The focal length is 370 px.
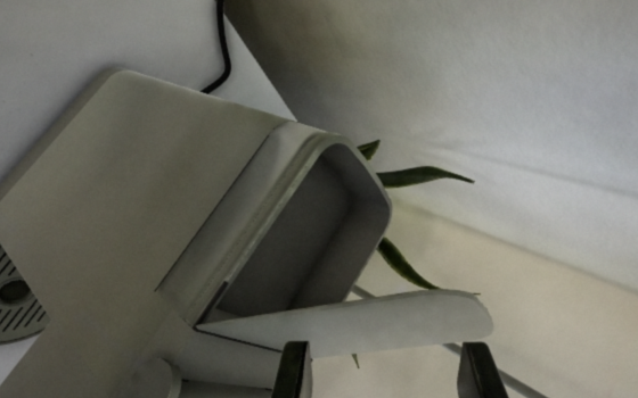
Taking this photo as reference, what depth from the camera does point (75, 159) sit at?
313 millimetres

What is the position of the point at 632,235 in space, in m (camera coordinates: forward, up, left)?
(0.584, -0.064, -0.543)

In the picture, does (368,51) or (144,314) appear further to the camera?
(368,51)

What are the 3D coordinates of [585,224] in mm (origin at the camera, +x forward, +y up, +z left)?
(643, -48, -497)

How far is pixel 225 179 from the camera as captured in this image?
0.710ft

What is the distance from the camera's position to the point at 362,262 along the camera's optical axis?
10.51 inches

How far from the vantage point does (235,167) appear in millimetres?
217

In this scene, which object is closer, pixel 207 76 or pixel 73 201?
pixel 73 201

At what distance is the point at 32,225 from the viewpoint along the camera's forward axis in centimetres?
29.2

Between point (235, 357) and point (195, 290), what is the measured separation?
0.043 m

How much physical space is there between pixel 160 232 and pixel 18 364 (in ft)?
0.339

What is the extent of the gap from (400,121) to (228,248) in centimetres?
64.1

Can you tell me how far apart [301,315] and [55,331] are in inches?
6.02

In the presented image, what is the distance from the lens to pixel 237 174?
8.39 inches

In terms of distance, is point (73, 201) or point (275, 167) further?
point (73, 201)

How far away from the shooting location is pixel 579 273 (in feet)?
2.543

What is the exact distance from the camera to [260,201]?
19.5cm

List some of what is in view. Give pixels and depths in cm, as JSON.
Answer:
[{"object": "green plant", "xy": [407, 177], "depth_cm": 33.5}, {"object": "black power cord", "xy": [228, 63], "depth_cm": 44.3}]
